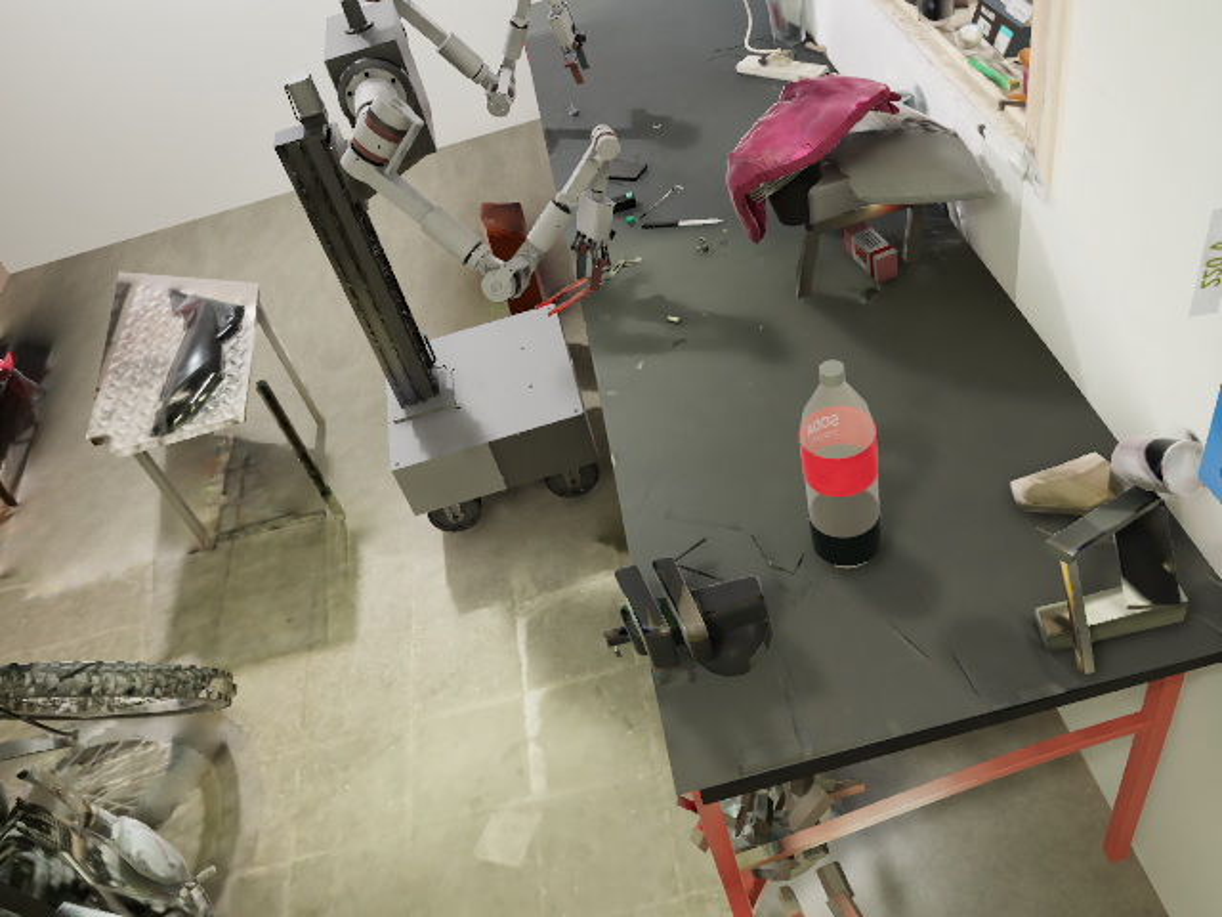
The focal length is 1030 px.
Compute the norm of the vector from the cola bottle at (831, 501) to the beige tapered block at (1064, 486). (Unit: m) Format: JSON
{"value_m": 0.40}
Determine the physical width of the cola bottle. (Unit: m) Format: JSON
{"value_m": 0.11}
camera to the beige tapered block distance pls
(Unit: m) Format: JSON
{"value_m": 1.62}
